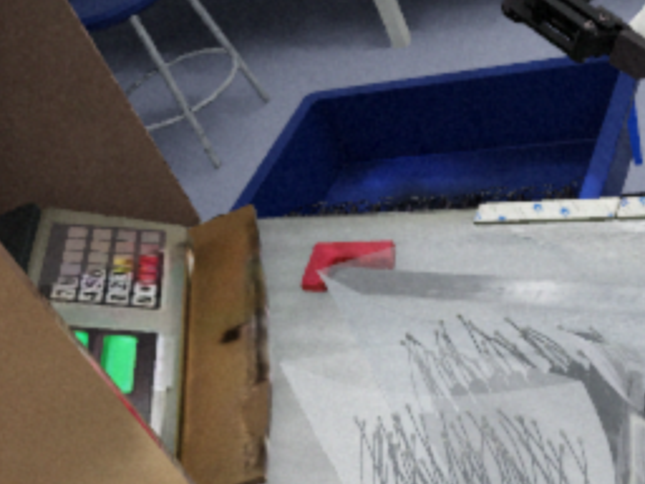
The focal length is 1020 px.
what is distance of pixel (253, 389) to the camera
A rough figure will do. Answer in a sentence.
The image puts pixel (253, 389) at a depth of 75 centimetres.
If I'm looking through this camera, how far away is pixel (91, 286)? A rough figure will do. Answer in a sentence.
In this image, the depth of pixel (91, 286) is roughly 83 centimetres.
Distance of pixel (560, 155) from the lens? A rough figure will do. Answer in a sentence.
Pixel (560, 155) is at a depth of 110 centimetres.
Looking at this photo, is pixel (124, 185) farther from the camera than pixel (265, 316)?
yep
How far away from the viewer does pixel (210, 391) sit? A rough figure will do. Answer in a sentence.
Pixel (210, 391) lies at roughly 77 centimetres from the camera.
What is the distance between the camera and pixel (44, 31)? A rough figure will do. Answer in a sentence.
The image puts pixel (44, 31) at a depth of 87 centimetres.
How far would I have to move to get from pixel (253, 389) to pixel (124, 185) in a straight line? A rough figure will do. Answer in a sentence.
Measured point to point, pixel (253, 389) and pixel (124, 185) are 29 centimetres apart.
